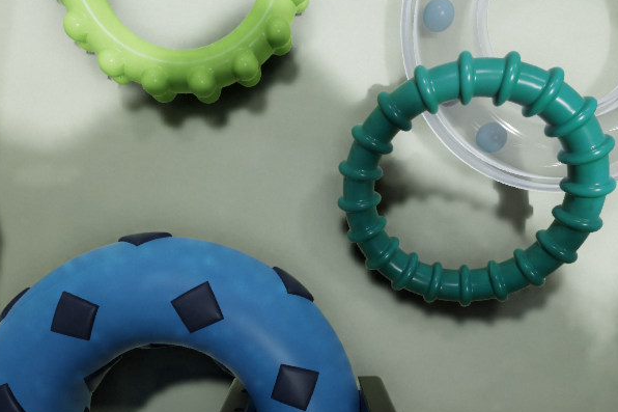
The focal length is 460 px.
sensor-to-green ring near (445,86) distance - 9.8cm.
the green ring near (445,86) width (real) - 6.0cm.
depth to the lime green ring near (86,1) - 11.4cm.
